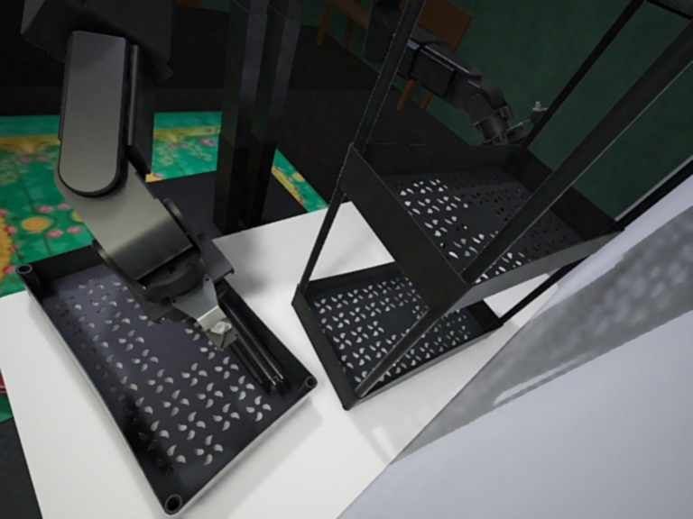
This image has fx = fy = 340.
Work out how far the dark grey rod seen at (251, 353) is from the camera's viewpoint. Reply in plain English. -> The depth is 0.457 meters.
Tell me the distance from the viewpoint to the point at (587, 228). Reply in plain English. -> Looks like 0.478 meters.
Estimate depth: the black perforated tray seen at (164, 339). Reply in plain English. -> Estimated at 0.443 meters.
